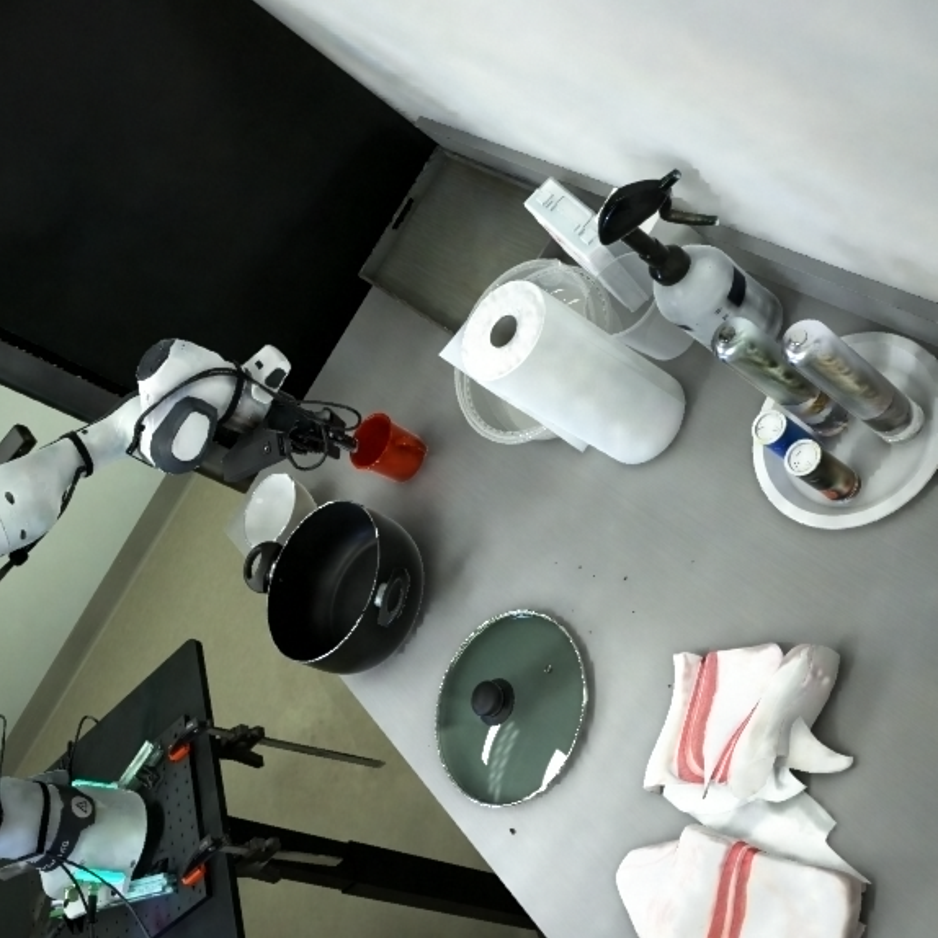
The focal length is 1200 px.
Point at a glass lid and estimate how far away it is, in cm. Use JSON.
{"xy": [528, 719], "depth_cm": 145.3}
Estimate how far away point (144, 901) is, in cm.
181.8
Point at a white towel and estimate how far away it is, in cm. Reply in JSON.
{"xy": [716, 711], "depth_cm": 128.7}
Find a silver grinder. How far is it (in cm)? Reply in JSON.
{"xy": [827, 373], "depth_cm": 115.6}
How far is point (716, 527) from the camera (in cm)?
140.1
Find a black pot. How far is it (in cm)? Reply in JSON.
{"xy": [361, 592], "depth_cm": 181.2}
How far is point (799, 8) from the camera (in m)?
0.727
